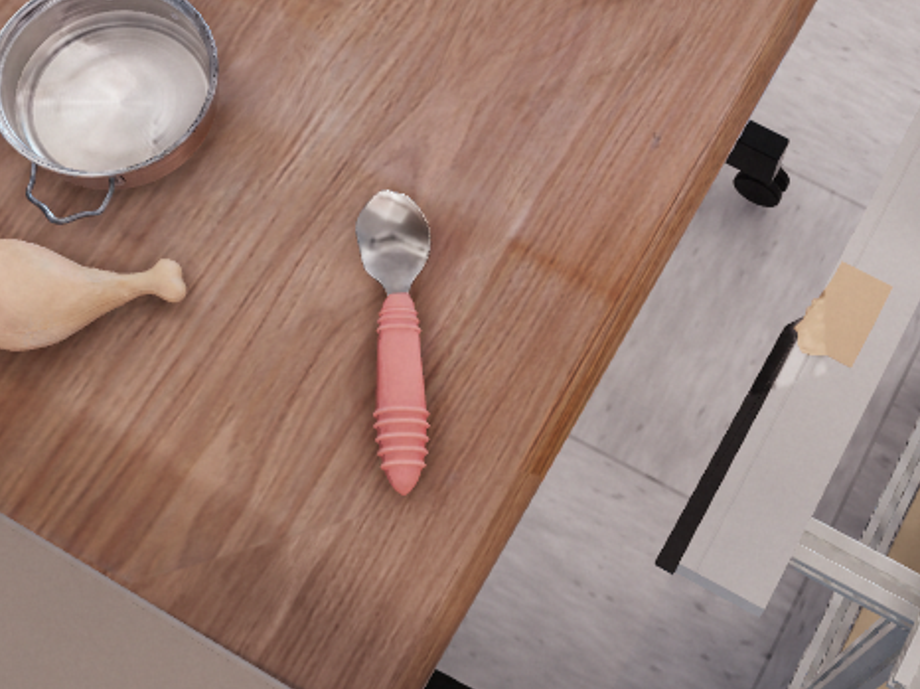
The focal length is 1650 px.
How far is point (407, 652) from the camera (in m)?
0.673
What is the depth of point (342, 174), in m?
0.747
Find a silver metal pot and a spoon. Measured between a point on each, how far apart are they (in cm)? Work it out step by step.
Silver metal pot: pixel (107, 115), depth ~ 74.8 cm
Spoon: pixel (387, 251), depth ~ 73.3 cm
Difference across the image ~ 14.3 cm
Depth difference = 74.8 - 73.3 = 1.5 cm
Total distance = sqrt(difference across the image**2 + depth difference**2) = sqrt(14.3**2 + 1.5**2) = 14.4 cm
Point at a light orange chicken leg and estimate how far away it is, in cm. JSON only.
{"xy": [20, 297], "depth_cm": 68.0}
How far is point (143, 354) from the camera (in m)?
0.711
